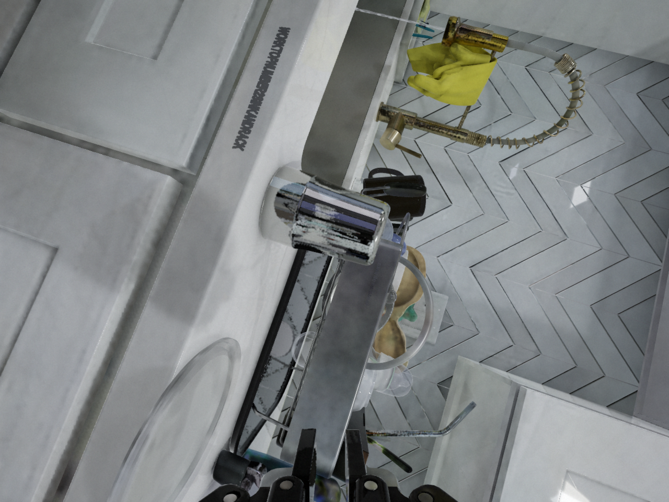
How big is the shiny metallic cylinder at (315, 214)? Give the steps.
Actual size ≈ 9.8 cm
Edge pixels: (264, 198), (381, 236)
Apparent size = √((381 − 264)² + (236 − 198)²) = 123 px
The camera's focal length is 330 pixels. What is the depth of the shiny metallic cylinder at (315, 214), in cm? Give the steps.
Depth = focal length × actual size ÷ apparent size = 330 × 9.8 ÷ 123 = 26.3 cm
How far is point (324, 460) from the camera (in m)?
0.369
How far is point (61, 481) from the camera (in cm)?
23.5
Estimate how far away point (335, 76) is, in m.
0.782
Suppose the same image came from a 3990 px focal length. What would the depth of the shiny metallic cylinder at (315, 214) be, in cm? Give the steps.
Depth = focal length × actual size ÷ apparent size = 3990 × 9.8 ÷ 123 = 317.9 cm
